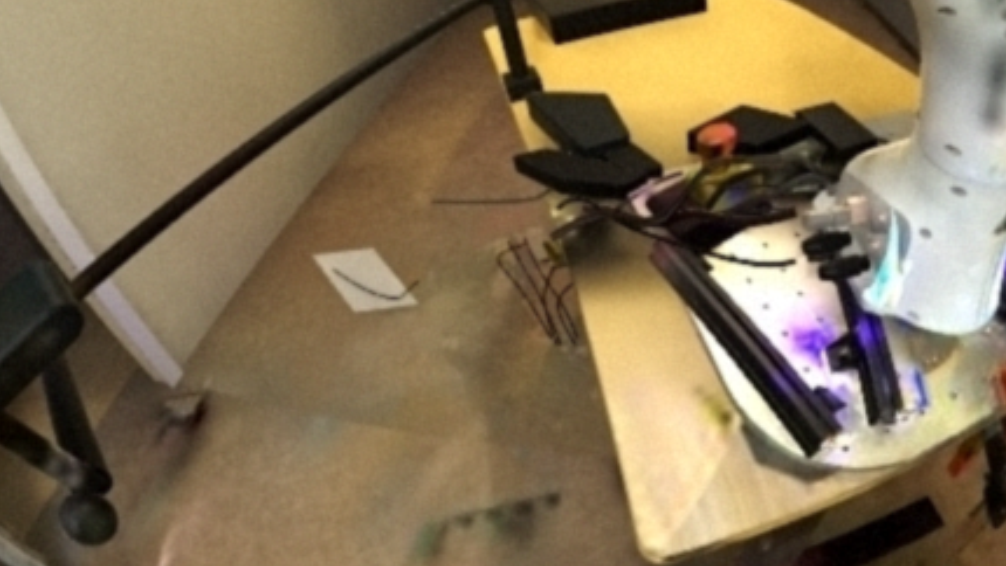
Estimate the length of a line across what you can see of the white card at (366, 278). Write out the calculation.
Actual size ≈ 18.5 cm
Edges: (344, 297), (384, 264)
Apparent size = √((384 − 344)² + (297 − 264)²) = 52 px
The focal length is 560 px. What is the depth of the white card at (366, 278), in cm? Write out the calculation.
Distance = focal length × actual size / apparent size = 560 × 18.5 / 52 = 199.2 cm
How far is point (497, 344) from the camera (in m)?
1.555
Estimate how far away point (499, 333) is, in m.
1.587
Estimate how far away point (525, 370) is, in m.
1.456
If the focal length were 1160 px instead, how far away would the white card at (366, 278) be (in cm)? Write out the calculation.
Distance = focal length × actual size / apparent size = 1160 × 18.5 / 52 = 412.7 cm
